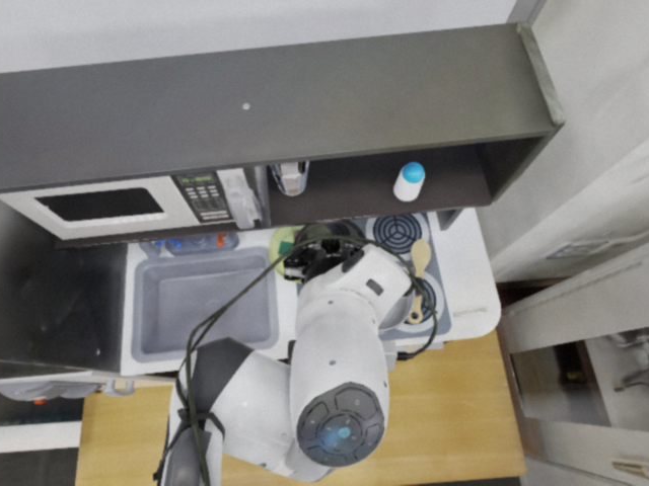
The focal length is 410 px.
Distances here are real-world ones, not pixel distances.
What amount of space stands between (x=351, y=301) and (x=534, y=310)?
987 mm

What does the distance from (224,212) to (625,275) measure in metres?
0.815

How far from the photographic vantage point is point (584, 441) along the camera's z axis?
40.71 inches

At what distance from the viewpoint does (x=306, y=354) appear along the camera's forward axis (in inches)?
13.62

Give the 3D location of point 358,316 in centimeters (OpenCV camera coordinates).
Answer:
(3.2, 7.0, 39.3)

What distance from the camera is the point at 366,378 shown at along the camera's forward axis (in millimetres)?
321

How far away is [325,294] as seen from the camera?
1.370 ft

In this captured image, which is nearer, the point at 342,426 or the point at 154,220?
the point at 342,426

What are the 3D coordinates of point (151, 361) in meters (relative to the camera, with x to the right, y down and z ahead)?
(-0.292, 0.201, 0.683)

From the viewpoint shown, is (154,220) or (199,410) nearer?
(199,410)

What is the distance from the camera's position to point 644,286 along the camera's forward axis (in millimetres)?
809

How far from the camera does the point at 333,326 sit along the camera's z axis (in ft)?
1.192

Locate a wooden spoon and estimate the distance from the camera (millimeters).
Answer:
[417, 256], 744 millimeters

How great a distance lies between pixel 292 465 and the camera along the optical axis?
14.24 inches

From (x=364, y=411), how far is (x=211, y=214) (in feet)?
1.046

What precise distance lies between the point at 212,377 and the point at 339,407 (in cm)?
12.1

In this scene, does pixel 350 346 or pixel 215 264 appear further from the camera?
pixel 215 264

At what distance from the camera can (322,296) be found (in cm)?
41.4
